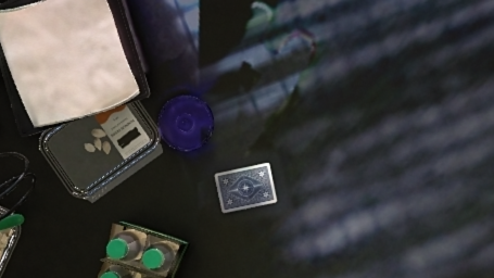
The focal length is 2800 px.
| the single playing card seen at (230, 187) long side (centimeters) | 9 |
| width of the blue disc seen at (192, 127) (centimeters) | 9 |
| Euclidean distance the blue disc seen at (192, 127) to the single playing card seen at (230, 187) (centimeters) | 11 |
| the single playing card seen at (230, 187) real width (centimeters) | 6 |
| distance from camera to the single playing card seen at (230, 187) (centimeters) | 435 |
